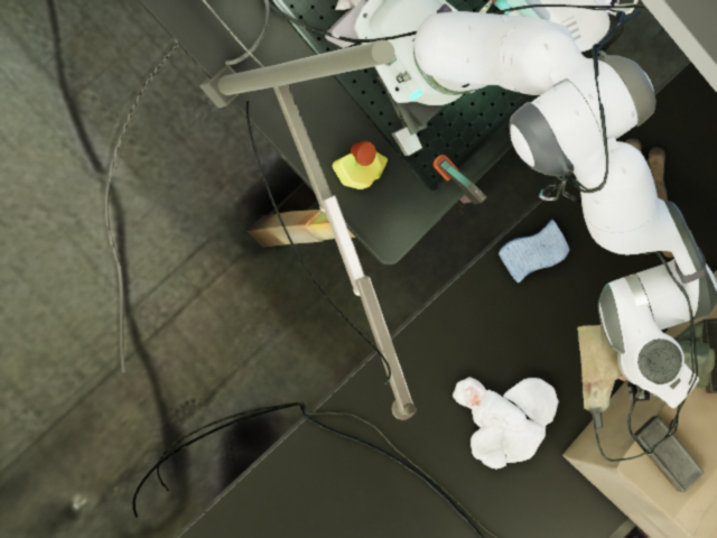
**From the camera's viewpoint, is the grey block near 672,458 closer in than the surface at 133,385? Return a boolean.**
True

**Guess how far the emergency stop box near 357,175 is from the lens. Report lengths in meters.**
About 4.62m

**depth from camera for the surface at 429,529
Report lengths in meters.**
About 4.84m

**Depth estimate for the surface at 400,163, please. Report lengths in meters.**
About 4.69m

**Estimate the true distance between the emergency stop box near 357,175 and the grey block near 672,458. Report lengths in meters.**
About 0.71m

